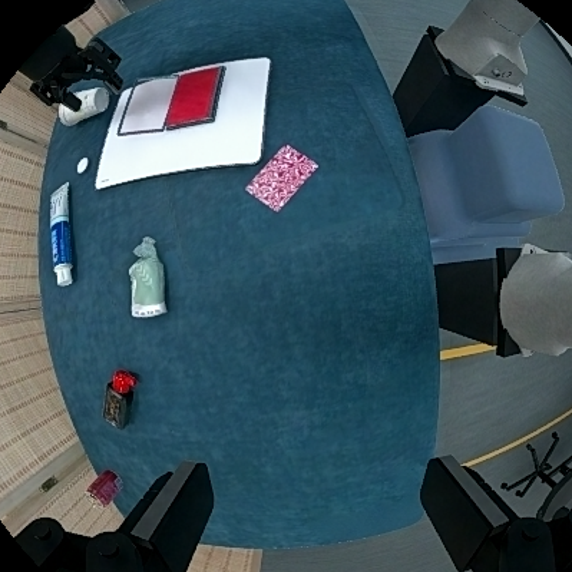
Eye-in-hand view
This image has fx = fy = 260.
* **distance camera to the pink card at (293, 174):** 31.6cm.
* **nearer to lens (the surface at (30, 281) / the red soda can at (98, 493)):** The red soda can at (98, 493).
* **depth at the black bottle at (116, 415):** 30.8cm.
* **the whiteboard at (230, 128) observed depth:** 31.6cm.
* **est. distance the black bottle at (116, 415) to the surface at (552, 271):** 66.4cm.
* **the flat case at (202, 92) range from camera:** 30.8cm.
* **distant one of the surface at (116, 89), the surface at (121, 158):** The surface at (121, 158).
